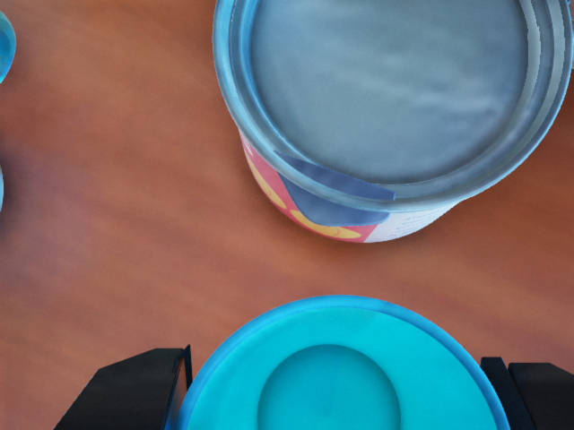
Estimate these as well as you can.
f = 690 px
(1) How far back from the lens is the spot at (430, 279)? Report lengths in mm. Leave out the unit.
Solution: 173
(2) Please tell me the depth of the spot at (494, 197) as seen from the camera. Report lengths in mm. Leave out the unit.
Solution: 176
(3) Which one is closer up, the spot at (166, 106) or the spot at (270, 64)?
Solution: spot at (270, 64)
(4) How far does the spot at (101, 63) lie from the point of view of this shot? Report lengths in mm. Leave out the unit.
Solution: 183
